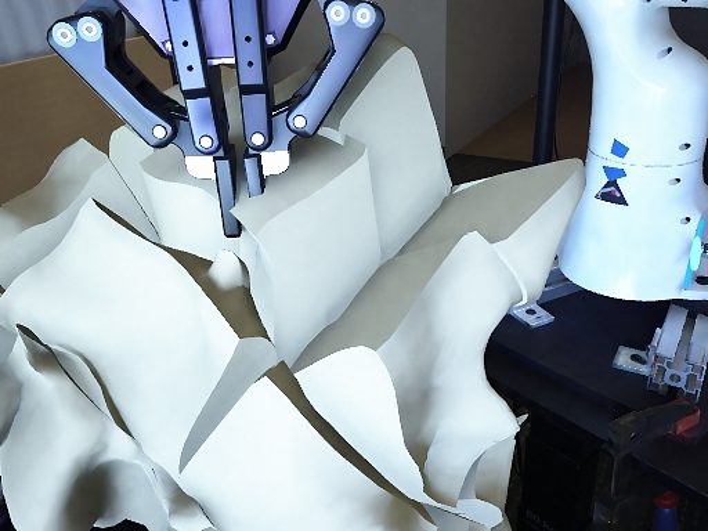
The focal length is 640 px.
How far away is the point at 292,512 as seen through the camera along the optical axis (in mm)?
265

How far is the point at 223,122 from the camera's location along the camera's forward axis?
0.904 ft

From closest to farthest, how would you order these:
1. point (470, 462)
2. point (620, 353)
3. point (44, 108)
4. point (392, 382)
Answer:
point (392, 382), point (470, 462), point (620, 353), point (44, 108)

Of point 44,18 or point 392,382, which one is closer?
point 392,382

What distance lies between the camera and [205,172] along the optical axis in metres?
0.270

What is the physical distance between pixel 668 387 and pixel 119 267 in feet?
1.808

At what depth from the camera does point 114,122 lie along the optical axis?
1.382 meters

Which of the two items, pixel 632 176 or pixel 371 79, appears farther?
pixel 632 176

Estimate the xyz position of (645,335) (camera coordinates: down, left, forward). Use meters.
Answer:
(0.077, -0.322, 0.706)

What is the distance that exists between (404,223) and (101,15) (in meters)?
0.165

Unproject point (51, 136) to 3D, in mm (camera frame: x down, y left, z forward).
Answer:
(-256, 598, 1262)

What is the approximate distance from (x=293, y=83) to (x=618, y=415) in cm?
46.5

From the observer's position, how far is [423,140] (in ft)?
1.054

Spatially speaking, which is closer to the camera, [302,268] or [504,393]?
[302,268]

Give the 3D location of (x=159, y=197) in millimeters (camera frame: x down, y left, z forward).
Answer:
(-35, 98, 322)

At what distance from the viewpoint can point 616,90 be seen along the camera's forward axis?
1.974 feet

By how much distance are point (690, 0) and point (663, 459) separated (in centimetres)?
40.1

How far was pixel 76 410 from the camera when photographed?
0.917 ft

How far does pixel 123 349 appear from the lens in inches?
11.74

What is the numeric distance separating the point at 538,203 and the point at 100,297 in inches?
7.90

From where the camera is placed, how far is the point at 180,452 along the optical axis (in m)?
0.281

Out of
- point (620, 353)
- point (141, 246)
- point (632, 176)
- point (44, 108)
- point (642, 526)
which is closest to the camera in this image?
point (141, 246)

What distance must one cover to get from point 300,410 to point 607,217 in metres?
0.499
